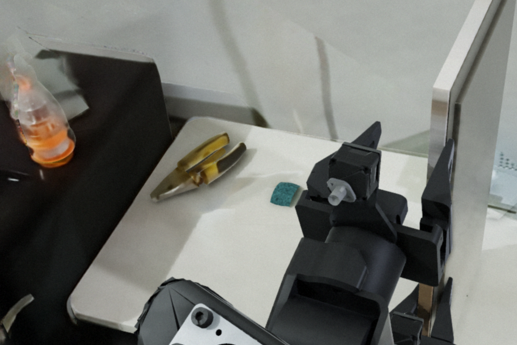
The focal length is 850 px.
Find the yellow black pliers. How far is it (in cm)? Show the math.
Location: (213, 171)
Opposite edges: (152, 200), (225, 149)
Span in the image = √((225 - 152)² + (200 - 149)²) = 89 px
Physical span ≈ 12.1 cm
Depth = focal length · physical span / span in the image = 850 · 12.1 / 89 = 115.6 cm
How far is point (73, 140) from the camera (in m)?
1.013
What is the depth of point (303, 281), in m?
0.558
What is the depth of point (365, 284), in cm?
55.2
